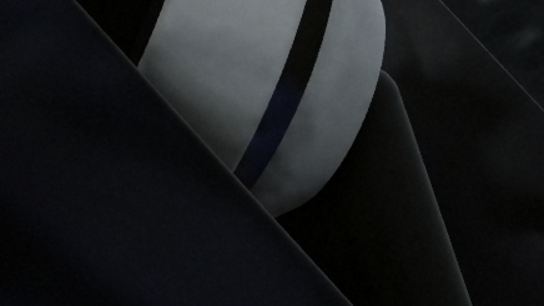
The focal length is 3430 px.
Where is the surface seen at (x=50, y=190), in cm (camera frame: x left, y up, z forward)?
(3.4, -0.6, 52.5)

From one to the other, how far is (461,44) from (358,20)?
0.110 metres

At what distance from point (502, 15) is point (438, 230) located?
89.7 cm

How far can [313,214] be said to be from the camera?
59.9cm

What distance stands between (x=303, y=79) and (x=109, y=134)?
5.6 cm

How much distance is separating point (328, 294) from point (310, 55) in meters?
0.068

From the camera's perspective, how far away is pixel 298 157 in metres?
0.576

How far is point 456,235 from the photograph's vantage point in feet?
2.200

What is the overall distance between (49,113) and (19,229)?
0.020 metres

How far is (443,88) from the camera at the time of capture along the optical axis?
0.683m

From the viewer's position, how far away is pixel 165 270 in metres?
0.520

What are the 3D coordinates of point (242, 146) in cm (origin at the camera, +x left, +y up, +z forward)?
(0.5, 0.1, 55.9)

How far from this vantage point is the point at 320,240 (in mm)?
602

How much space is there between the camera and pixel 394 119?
600mm

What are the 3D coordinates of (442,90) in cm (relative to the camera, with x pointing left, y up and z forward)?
(-3.4, 1.2, 68.3)

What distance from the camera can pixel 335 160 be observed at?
58.7 cm

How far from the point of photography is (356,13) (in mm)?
579
